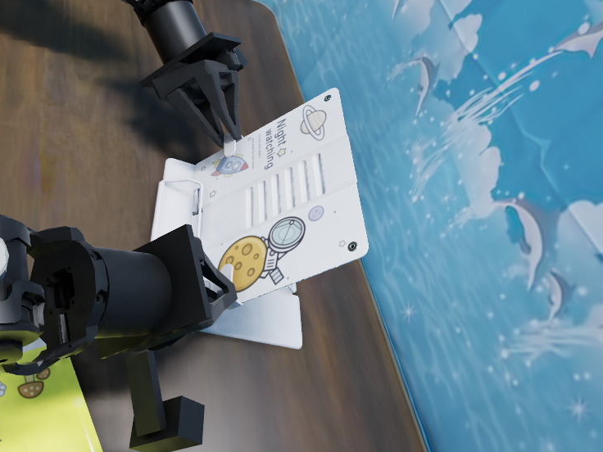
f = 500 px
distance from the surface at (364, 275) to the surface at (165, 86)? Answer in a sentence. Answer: The estimated distance from the surface at (165, 86) to the surface at (364, 275) is 32.3 centimetres.
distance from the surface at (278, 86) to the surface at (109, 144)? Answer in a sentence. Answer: The estimated distance from the surface at (109, 144) to the surface at (278, 86) is 32.1 centimetres.
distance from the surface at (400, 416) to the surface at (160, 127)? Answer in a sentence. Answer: The estimated distance from the surface at (160, 127) to the surface at (400, 416) is 42.5 centimetres.
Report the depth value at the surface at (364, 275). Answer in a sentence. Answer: From the viewpoint of this photo, the surface at (364, 275) is 62.8 centimetres away.
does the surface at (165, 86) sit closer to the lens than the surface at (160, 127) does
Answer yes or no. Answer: Yes.
